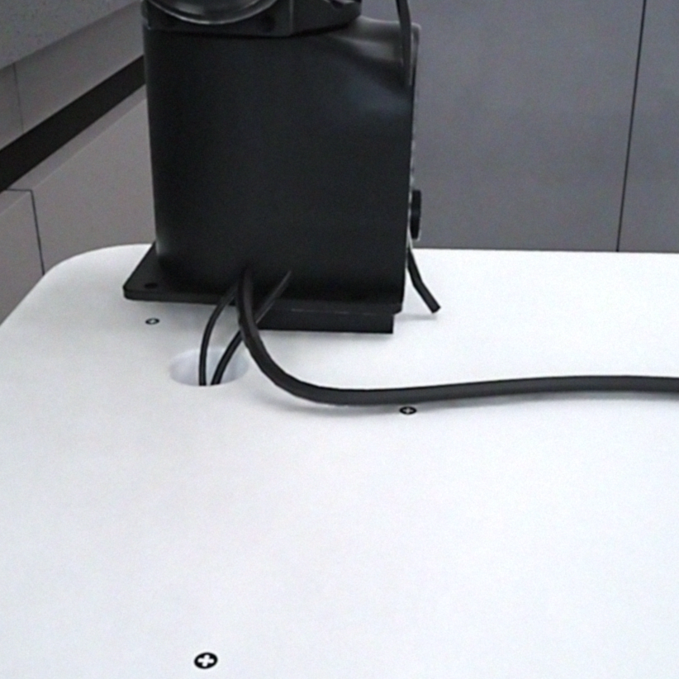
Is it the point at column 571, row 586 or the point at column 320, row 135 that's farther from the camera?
The point at column 320, row 135 is further away.
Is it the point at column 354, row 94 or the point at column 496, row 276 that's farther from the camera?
The point at column 496, row 276 is further away.
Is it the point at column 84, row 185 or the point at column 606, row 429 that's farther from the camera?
The point at column 84, row 185 is further away.
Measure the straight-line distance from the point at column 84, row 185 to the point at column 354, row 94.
Straight line: 45.7 centimeters.
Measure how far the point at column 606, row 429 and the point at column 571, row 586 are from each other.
Estimated: 7.1 centimeters.
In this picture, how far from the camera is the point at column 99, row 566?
About 24.5 centimeters from the camera.
